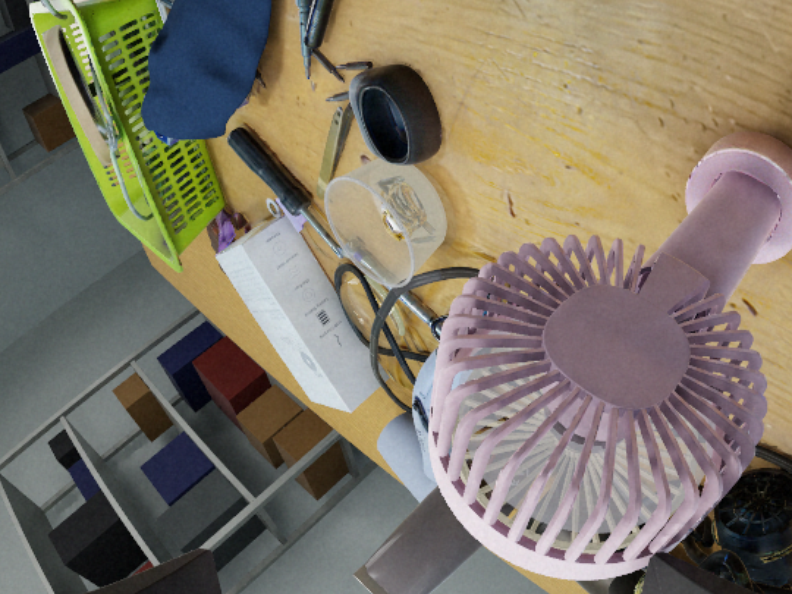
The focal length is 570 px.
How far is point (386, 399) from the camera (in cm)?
52.8
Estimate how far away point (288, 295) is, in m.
0.438
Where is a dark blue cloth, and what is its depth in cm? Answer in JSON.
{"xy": [220, 53], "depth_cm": 29.9}
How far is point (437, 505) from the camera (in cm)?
32.3
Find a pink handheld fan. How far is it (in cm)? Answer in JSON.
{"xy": [602, 376], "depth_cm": 9.8}
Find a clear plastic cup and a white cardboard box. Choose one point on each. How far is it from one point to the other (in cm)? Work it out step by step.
Clear plastic cup: at (345, 210), depth ≈ 32.8 cm
White cardboard box: at (251, 266), depth ≈ 42.5 cm
Offset across the image ≈ 9.1 cm
Depth offset = 42.5 - 32.8 = 9.7 cm
Total distance = √(offset across the image² + depth offset²) = √(9.1² + 9.7²) = 13.3 cm
